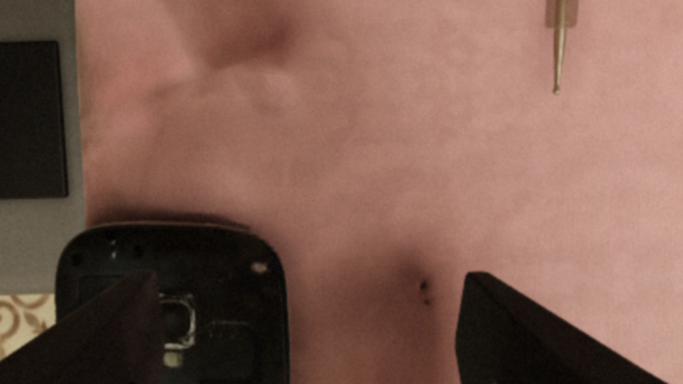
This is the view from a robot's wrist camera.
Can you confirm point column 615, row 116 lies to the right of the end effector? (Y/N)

Y

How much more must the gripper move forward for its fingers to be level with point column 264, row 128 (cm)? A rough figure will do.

8 centimeters

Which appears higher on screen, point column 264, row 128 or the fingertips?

point column 264, row 128

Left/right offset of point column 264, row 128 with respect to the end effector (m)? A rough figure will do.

left: 0.01 meters

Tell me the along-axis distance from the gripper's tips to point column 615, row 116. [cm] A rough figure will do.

8 centimeters

